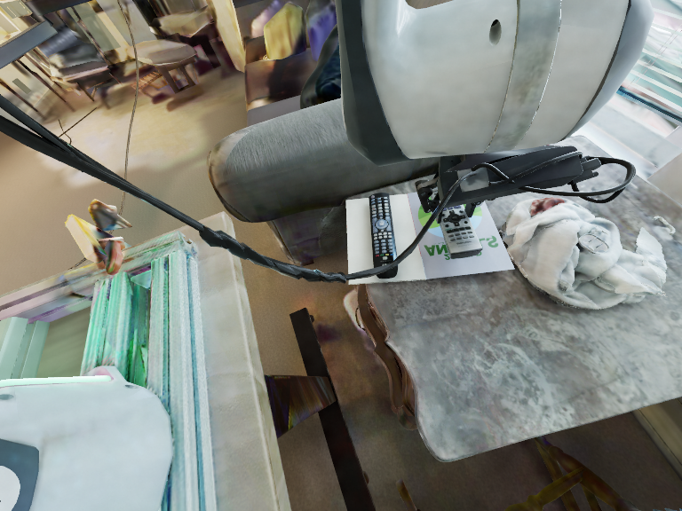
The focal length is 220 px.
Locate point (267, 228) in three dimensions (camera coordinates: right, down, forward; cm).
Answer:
(-42.5, -15.7, 130.4)

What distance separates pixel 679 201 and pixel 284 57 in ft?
5.535

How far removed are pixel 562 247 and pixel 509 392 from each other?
0.256 m

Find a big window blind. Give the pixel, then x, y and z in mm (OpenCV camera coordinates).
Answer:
(671,117), at (742, -310, 504)

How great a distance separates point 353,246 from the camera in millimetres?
498

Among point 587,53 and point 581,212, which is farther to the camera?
point 581,212

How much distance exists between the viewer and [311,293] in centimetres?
107.7

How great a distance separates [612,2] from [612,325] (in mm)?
472

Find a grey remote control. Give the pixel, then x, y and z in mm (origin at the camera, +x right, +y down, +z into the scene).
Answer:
[451, 219], at (209, -68, 425)

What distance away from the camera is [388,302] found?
0.432m

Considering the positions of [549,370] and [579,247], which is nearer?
[549,370]

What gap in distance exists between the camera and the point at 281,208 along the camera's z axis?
0.567 meters

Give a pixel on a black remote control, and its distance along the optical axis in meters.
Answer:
(377, 200), 0.516 meters

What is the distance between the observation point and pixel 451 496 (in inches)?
27.38

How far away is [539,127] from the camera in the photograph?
14.4 centimetres

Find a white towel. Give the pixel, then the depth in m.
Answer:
(551,220), 0.407 m

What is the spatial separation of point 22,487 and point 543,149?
0.465 metres

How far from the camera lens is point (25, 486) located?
12.0 cm

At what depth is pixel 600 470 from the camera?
68.5cm

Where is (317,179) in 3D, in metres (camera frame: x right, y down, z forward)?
(-0.054, -0.175, 0.519)

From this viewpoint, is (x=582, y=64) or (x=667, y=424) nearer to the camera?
(x=582, y=64)
